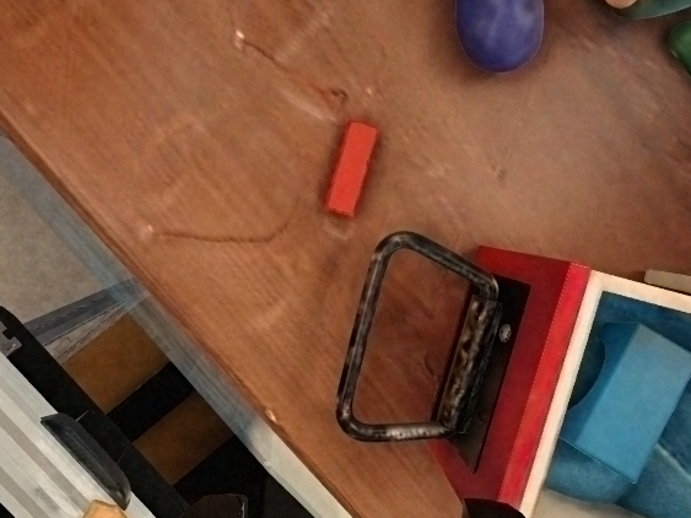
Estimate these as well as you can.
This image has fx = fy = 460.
[request] is the blue block seen at (638, 365) further away than 380 mm from cam
[reply] no
[request] Can you tell how far the drawer seen at (503, 307) is from the camera?
[reply] 209 mm
[request] Farther one, pixel (3, 289) or pixel (453, 464)?
[reply] pixel (3, 289)
[request] Which one's further back, pixel (478, 431) or pixel (546, 189)?
[reply] pixel (546, 189)
[request] What distance separates the blue block seen at (638, 365) from the red toy brick seen at (347, 177)?
[reply] 155 mm
[request] Pixel (357, 318) and the drawer seen at (503, 307): distance?
[reply] 66 mm
